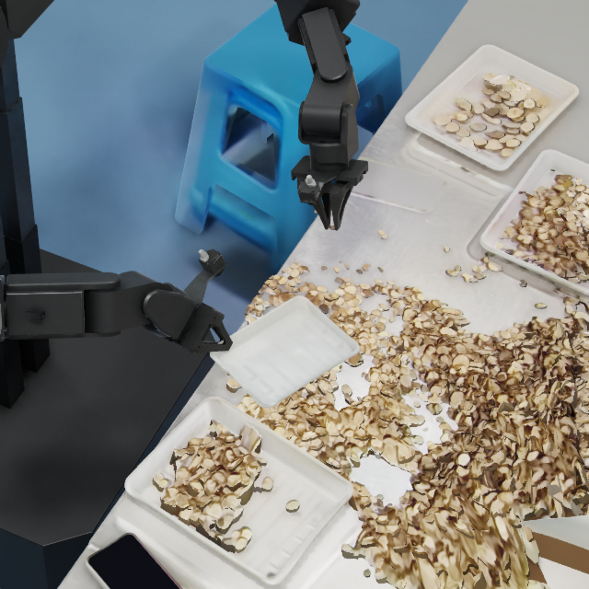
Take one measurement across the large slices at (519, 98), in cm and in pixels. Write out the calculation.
Physical size ≈ 11.2 cm
Edges: (484, 98), (547, 98)
Size in the image = 547 - 484 = 63 px
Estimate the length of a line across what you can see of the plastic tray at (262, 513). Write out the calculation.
Physical size ≈ 26.3 cm
Edges: (164, 438), (316, 537)
Size in the image = √((316 - 164)² + (537 - 438)²) = 181 px
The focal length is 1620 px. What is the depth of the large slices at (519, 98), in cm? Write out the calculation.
Distance = focal length × physical size / size in the image = 1620 × 11.2 / 63 = 288.0 cm
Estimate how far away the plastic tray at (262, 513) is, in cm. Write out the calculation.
Distance = focal length × physical size / size in the image = 1620 × 26.3 / 181 = 235.4 cm
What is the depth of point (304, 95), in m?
3.273
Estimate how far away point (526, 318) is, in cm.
249.7
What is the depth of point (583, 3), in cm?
303.0
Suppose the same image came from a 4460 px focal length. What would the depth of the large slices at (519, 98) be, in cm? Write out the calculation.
Distance = focal length × physical size / size in the image = 4460 × 11.2 / 63 = 792.9 cm
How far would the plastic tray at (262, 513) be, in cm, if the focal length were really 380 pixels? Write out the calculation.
Distance = focal length × physical size / size in the image = 380 × 26.3 / 181 = 55.2 cm
